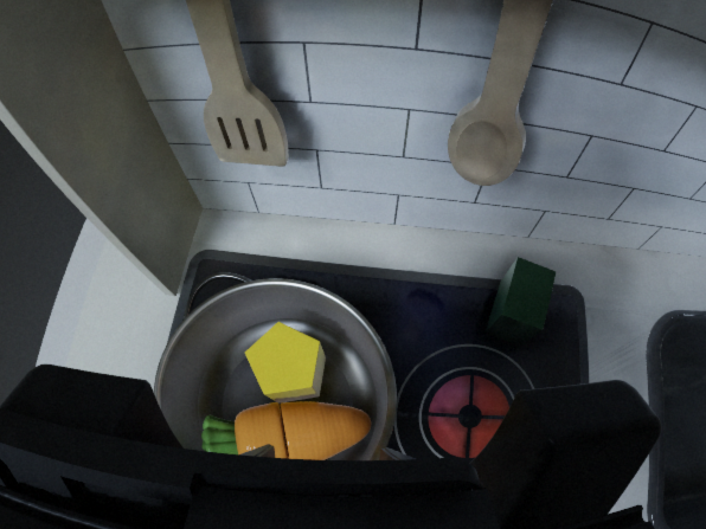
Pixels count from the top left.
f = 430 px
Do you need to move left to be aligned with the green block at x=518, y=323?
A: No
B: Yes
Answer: A
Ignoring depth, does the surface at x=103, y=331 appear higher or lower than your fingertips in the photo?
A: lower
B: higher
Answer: B
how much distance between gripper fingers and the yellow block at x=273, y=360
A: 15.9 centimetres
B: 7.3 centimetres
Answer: B
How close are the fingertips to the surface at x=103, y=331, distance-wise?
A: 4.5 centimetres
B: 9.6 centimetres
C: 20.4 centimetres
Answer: C
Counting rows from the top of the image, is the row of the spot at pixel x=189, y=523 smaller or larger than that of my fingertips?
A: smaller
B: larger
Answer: B
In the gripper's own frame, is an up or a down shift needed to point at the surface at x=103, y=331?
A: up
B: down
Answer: B
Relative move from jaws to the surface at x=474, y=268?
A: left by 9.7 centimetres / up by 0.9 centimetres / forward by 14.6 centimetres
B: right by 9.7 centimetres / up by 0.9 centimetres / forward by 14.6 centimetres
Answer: B
